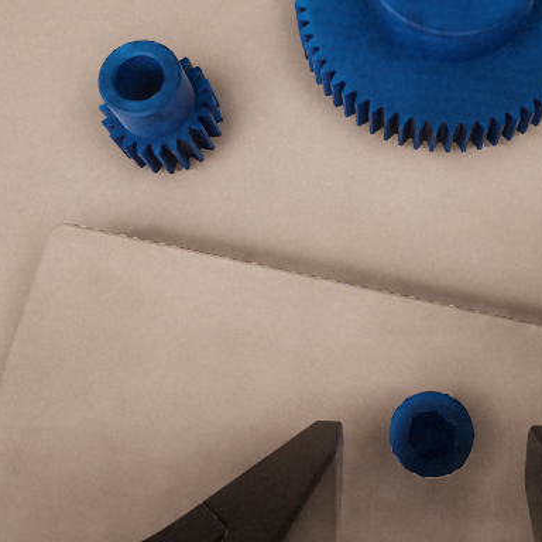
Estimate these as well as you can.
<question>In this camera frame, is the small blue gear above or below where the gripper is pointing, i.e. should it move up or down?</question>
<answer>Up</answer>
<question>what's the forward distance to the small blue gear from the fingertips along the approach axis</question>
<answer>About 32 millimetres</answer>
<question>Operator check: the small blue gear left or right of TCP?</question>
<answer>Left</answer>
